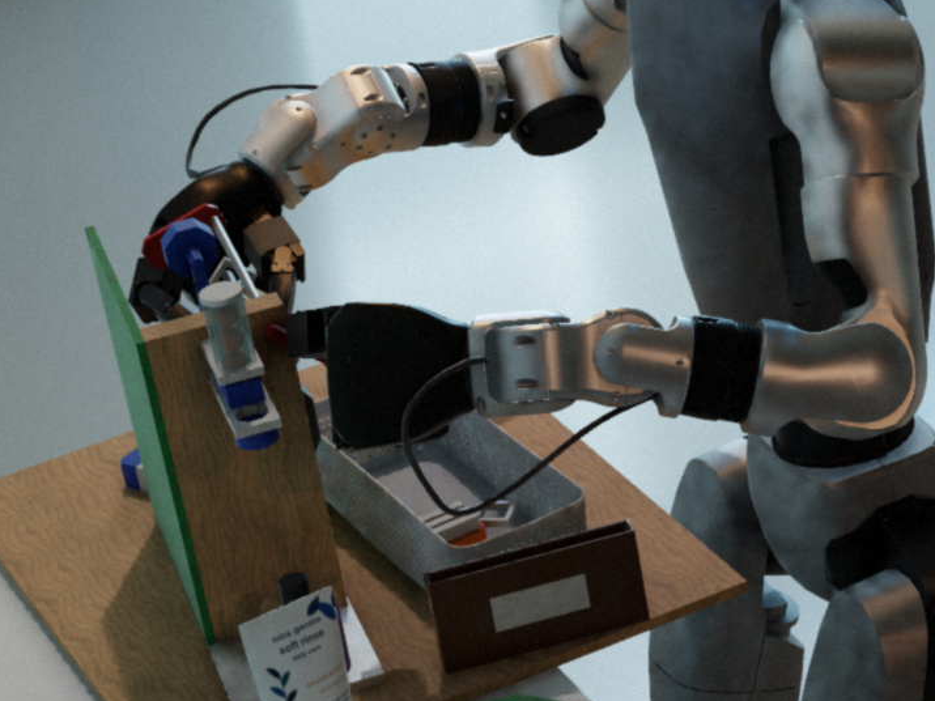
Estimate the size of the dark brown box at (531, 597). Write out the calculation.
True span ≈ 13.1 cm
Edges: (432, 624), (640, 569)
Span in pixels = √((640 − 432)² + (624 − 569)²) = 215 px
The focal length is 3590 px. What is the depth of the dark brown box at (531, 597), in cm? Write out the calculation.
Distance from the camera = focal length × true span / span in pixels = 3590 × 13.1 / 215 = 218.7 cm
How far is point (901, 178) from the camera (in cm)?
209.2
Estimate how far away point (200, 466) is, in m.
2.20
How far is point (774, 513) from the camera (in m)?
2.38
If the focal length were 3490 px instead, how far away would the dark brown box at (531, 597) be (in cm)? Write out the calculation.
Distance from the camera = focal length × true span / span in pixels = 3490 × 13.1 / 215 = 212.6 cm
